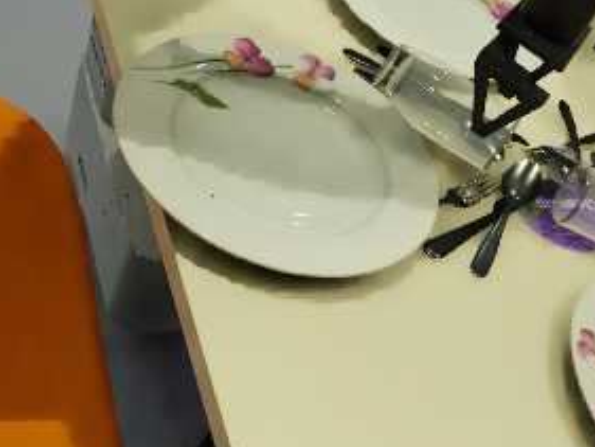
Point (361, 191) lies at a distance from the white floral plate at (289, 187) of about 6.5cm.
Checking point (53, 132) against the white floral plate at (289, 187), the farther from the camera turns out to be point (53, 132).
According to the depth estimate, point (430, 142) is 77.2cm from the camera.
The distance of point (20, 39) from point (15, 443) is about 130.6cm.
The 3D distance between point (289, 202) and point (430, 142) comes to 20.1cm.
